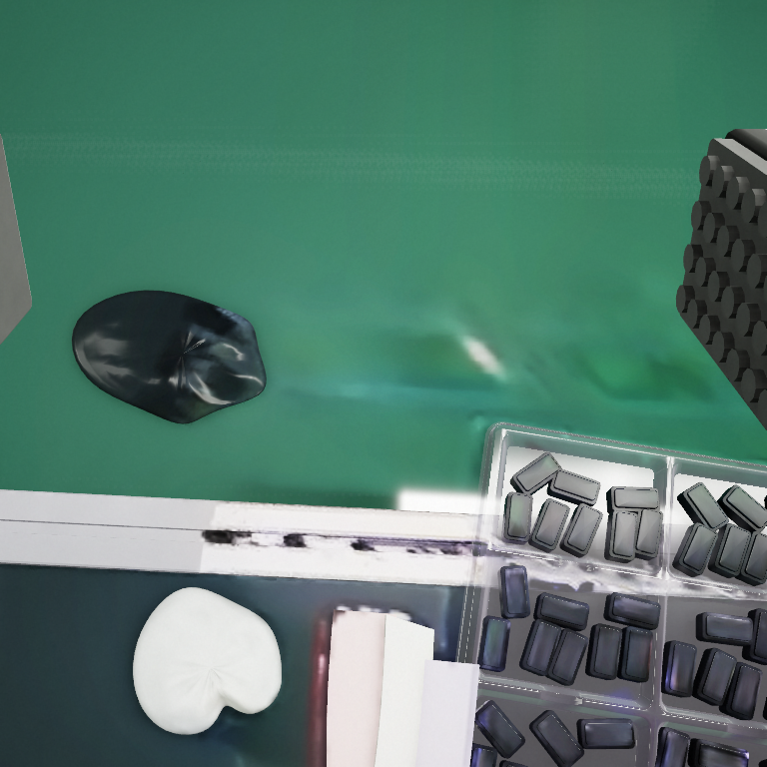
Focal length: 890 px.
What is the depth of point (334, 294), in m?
0.56
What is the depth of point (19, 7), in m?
0.64
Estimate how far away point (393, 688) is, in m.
0.47
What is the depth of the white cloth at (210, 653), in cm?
46.0
